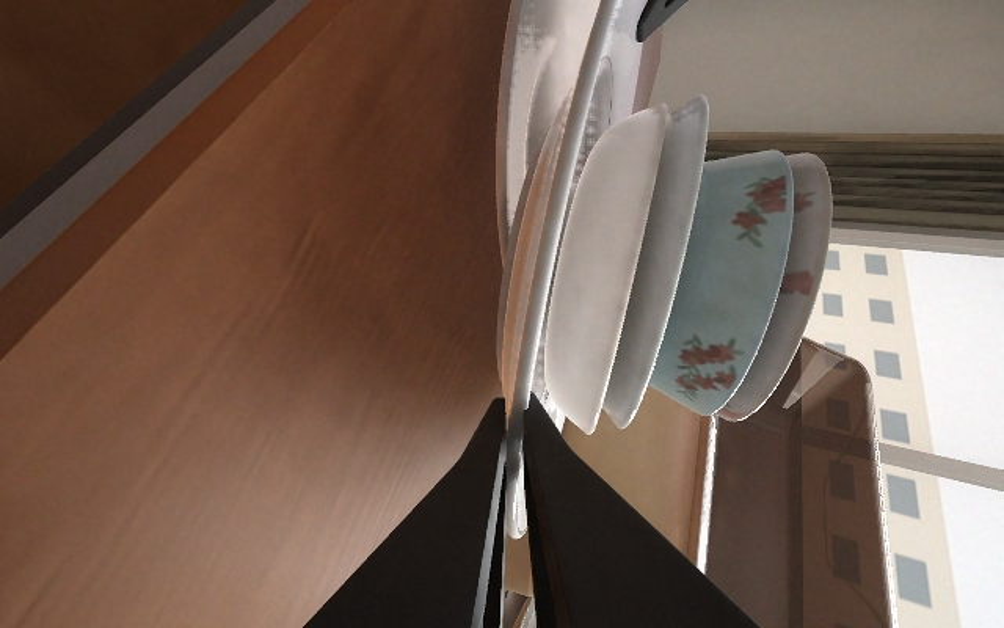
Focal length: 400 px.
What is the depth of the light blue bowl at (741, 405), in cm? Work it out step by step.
True span ≈ 9.4 cm
Edges: (749, 416), (820, 159)
Span in pixels = √((820 - 749)² + (416 - 159)²) = 267 px
Depth = focal length × true span / span in pixels = 400 × 9.4 / 267 = 14.1 cm
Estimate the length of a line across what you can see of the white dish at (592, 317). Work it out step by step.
True span ≈ 11.6 cm
Edges: (563, 414), (627, 117)
Span in pixels = √((627 - 563)² + (414 - 117)²) = 304 px
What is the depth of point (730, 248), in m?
0.13
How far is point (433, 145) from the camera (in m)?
0.17
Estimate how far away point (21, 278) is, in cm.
7.6
